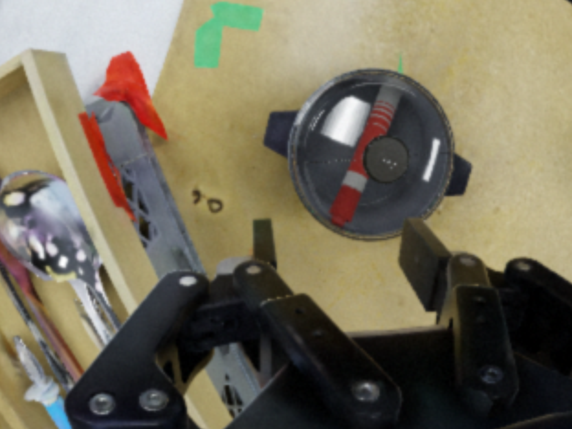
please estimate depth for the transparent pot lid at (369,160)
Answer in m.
0.267 metres.
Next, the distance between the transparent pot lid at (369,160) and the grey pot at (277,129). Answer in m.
0.072 metres.
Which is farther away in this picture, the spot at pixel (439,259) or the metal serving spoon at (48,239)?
The metal serving spoon at (48,239).
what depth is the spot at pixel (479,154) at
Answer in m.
0.363 metres.
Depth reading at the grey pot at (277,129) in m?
0.300 metres.
